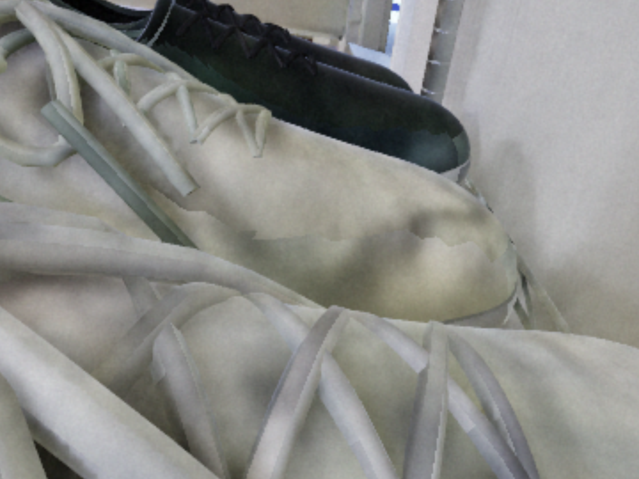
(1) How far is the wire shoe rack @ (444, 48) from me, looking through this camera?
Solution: 15 inches
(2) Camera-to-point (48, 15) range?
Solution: 5 inches
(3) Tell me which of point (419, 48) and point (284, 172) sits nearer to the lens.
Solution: point (284, 172)
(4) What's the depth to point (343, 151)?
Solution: 6 inches
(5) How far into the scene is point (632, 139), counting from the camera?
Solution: 8 inches
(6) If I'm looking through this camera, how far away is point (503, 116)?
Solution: 13 inches
